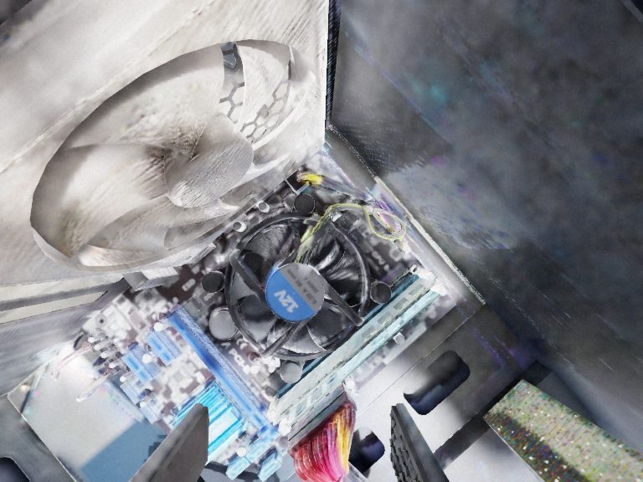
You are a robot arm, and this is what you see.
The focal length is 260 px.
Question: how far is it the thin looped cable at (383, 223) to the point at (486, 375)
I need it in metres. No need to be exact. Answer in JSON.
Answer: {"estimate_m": 0.15}

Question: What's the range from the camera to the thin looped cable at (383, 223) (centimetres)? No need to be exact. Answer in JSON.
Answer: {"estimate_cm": 17}

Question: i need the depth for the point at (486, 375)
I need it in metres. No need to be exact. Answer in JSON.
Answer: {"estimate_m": 0.20}

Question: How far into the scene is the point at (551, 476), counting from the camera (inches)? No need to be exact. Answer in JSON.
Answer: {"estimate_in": 5}

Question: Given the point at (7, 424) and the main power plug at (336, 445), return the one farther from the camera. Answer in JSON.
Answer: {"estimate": "point at (7, 424)"}

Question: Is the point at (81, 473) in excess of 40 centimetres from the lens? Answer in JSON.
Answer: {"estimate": false}

